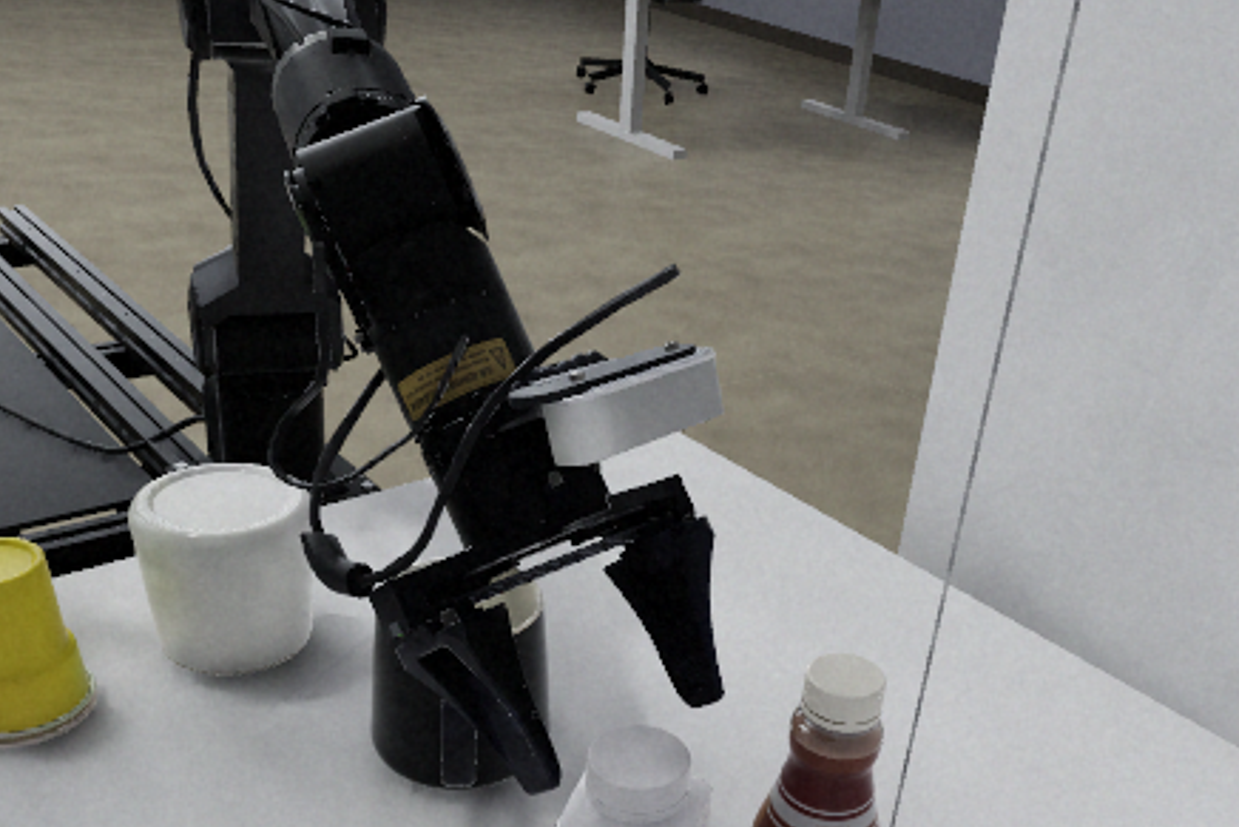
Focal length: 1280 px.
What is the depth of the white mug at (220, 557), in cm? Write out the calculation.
True size ≈ 12.0 cm
Edges: (220, 463), (220, 673)
Apparent size = 673 − 463 = 210 px
Distance = focal length × true size ÷ apparent size = 1280 × 12.0 ÷ 210 = 73.1 cm
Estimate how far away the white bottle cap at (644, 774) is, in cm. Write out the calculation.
True size ≈ 4.0 cm
Edges: (585, 774), (690, 774)
Apparent size = 690 − 585 = 105 px
Distance = focal length × true size ÷ apparent size = 1280 × 4.0 ÷ 105 = 48.8 cm
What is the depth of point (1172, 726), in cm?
77.7
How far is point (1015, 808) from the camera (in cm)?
69.4
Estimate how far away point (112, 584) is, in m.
0.776
